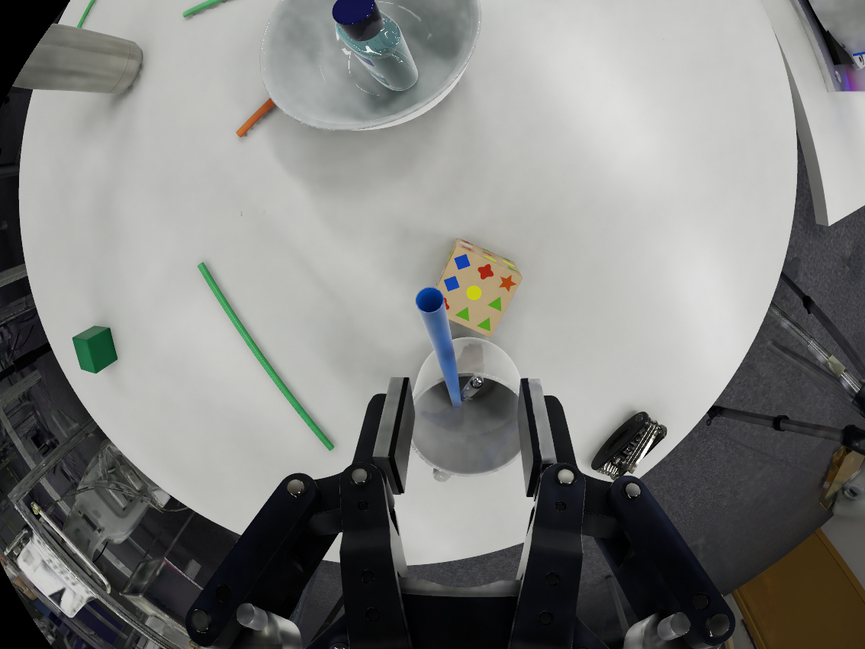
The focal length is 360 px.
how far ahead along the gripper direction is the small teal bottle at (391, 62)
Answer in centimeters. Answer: 15.3
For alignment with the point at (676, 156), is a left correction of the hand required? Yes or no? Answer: no
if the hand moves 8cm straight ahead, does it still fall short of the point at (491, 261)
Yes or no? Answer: yes
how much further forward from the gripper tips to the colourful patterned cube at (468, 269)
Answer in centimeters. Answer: 13.6
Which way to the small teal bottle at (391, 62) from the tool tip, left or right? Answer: left
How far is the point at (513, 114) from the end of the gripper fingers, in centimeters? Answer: 24.2
